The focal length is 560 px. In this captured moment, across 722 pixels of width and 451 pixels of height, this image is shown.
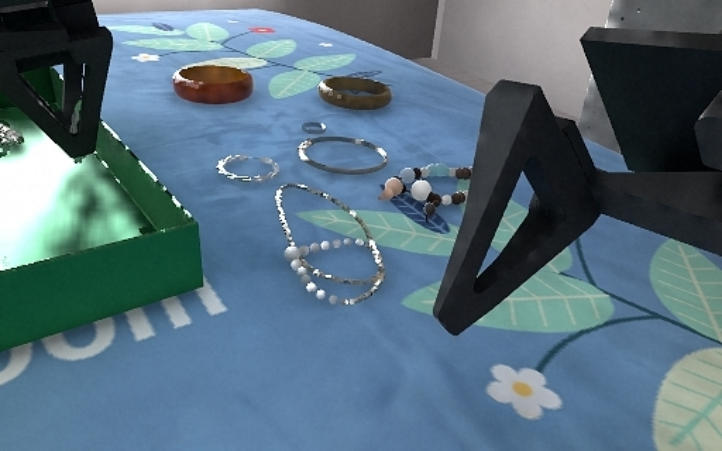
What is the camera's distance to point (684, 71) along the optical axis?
6.21 inches

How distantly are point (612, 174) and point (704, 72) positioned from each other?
0.049 meters

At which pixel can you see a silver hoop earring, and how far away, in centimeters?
[265,159], 39.8 centimeters

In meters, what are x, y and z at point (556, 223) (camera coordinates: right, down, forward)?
(0.070, -0.001, 0.201)

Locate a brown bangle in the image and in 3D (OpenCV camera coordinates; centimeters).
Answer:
[343, 83], at (-1.8, -14.6, 57.6)

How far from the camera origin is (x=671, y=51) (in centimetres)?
15.5

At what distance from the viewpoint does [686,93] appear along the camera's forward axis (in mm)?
164

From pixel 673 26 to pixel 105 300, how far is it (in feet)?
2.089

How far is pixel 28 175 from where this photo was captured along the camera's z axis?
348mm

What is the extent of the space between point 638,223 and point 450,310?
79mm

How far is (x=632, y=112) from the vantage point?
0.616 feet

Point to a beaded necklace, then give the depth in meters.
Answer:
[291, 257], 0.288 meters

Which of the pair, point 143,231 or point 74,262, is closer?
point 74,262

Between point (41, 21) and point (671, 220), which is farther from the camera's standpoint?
point (41, 21)

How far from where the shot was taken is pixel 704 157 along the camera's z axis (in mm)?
147

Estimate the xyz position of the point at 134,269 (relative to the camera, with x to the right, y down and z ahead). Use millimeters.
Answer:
(-97, 19, 240)

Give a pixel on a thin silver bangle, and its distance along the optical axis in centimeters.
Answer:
[377,168], 40.8 centimeters

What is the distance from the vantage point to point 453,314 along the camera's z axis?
0.178 meters

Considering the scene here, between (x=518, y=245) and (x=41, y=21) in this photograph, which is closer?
(x=518, y=245)

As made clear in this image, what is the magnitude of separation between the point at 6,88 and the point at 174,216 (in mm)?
118

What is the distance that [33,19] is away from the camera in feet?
1.098

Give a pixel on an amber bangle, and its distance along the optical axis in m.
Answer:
(222, 90), 0.494 m

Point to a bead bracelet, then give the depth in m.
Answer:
(391, 188), 0.374 m
